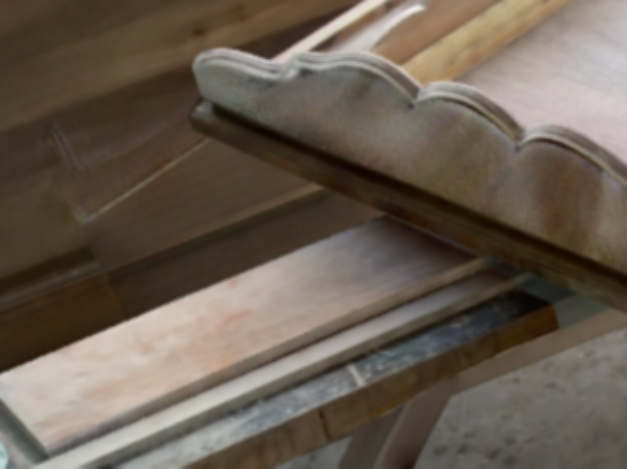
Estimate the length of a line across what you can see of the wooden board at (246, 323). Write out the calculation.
True size ≈ 46.5 cm
Edge pixels: (13, 421), (449, 238)
Apparent size = √((449 − 13)² + (421 − 238)²) = 473 px
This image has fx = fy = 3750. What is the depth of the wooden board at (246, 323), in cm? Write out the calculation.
Distance from the camera = focal length × true size ÷ apparent size = 3750 × 46.5 ÷ 473 = 368.7 cm
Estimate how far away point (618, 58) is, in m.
3.963
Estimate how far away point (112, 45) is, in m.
4.414
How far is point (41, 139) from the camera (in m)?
4.406
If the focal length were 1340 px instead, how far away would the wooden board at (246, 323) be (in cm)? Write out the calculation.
Distance from the camera = focal length × true size ÷ apparent size = 1340 × 46.5 ÷ 473 = 131.7 cm
